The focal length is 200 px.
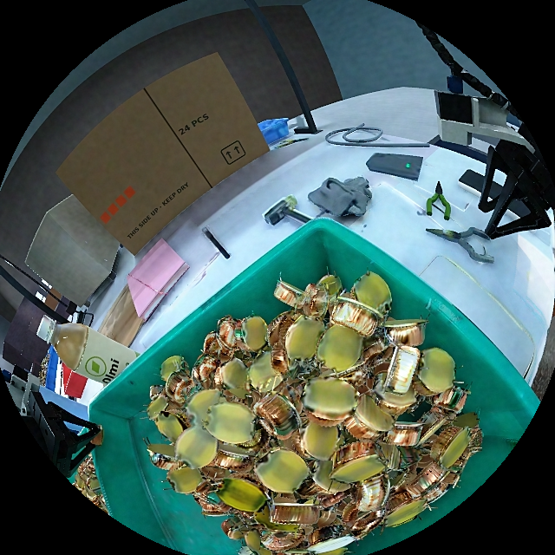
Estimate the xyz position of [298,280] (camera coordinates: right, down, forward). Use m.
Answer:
(0.022, 0.003, 0.207)

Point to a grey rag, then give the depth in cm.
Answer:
(336, 191), 28.5 cm

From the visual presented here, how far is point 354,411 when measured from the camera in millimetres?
88

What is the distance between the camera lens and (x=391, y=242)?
0.734 feet

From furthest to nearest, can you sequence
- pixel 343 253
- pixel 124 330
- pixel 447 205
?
pixel 124 330 > pixel 447 205 > pixel 343 253

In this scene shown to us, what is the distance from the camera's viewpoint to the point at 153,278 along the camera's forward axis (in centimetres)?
36.8

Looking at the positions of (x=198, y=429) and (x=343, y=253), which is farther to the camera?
(x=343, y=253)

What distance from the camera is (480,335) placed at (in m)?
0.07

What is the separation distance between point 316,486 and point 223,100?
78.5 cm

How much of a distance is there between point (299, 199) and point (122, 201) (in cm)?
53.3

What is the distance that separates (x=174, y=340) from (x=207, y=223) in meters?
0.34

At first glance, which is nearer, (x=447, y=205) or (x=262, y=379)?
(x=262, y=379)

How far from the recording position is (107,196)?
0.42 metres

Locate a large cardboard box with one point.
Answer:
[149,137]

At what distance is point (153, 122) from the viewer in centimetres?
37.4

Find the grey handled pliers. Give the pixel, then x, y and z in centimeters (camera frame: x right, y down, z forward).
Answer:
(453, 238), at (21.9, -4.9, 17.9)

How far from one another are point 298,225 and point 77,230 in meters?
0.73

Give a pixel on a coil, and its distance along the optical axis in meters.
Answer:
(369, 318), 0.108 meters

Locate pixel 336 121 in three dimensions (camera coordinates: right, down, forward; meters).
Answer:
(0.239, -0.636, 0.624)

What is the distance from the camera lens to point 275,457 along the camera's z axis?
3.22 inches

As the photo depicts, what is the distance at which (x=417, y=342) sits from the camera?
0.320ft
